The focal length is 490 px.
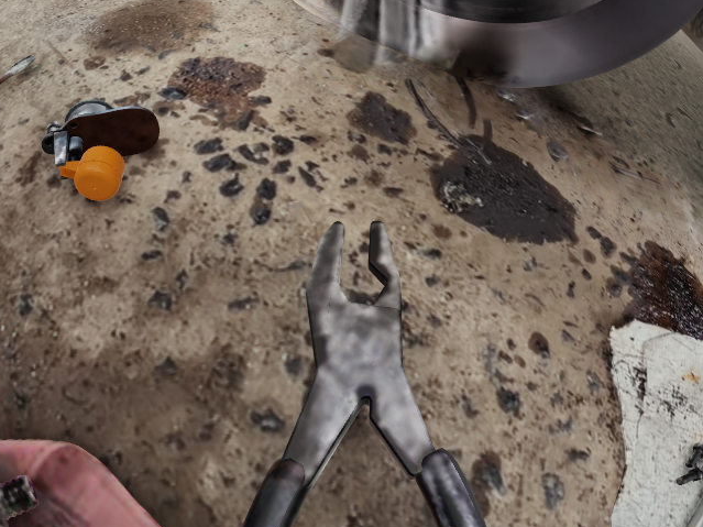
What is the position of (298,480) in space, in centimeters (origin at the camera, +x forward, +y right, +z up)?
(10.3, -1.2, -4.9)

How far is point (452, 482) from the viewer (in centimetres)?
10.1

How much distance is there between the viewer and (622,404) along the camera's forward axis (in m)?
0.26

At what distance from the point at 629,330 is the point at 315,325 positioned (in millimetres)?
262

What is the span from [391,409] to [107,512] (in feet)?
0.45

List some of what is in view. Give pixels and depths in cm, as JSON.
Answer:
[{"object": "black handled pliers", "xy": [347, 336], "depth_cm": 12.3}, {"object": "metal mechanical component", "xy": [132, 130], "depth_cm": 25.5}]

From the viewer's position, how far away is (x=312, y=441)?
0.11 metres

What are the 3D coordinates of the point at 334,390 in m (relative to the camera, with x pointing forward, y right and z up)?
(0.115, -0.004, -0.031)

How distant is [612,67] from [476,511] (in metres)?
0.40

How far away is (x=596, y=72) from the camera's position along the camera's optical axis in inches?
14.37

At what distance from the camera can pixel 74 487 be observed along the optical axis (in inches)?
6.37

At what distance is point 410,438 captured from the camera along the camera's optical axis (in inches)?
4.26

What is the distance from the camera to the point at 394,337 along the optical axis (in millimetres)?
122

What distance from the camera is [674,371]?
0.28 meters

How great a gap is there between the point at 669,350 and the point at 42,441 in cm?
38.3
